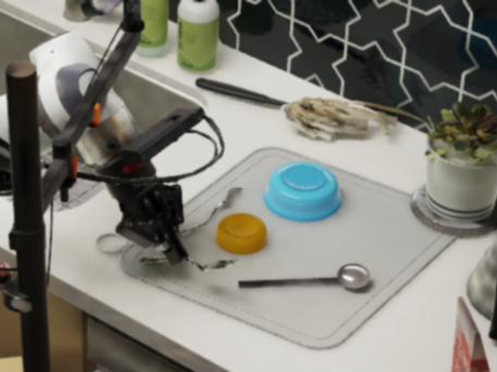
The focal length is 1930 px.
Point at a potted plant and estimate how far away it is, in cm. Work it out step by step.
Position in the image: (474, 144)
Edges: (463, 221), (473, 106)
Apparent span = sqrt((473 - 463)^2 + (221 - 106)^2) = 115 px
True span ≈ 17.1 cm
Distance = focal length * true span / apparent span = 1930 * 17.1 / 115 = 287.0 cm
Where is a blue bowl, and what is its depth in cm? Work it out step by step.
Position in the image: (309, 195)
Edges: (268, 183), (342, 201)
Apparent span = sqrt((342 - 268)^2 + (201 - 183)^2) = 76 px
True span ≈ 11.5 cm
Distance = focal length * true span / apparent span = 1930 * 11.5 / 76 = 292.0 cm
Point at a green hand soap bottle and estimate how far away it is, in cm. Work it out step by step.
Position in the image: (198, 44)
Edges: (177, 36), (218, 37)
Apparent span = sqrt((218 - 177)^2 + (37 - 36)^2) = 41 px
True span ≈ 6.7 cm
Distance = focal length * true span / apparent span = 1930 * 6.7 / 41 = 315.4 cm
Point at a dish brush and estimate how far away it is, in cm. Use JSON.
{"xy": [330, 114], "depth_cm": 302.8}
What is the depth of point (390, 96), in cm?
307.0
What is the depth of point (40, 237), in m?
2.299
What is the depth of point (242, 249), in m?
2.797
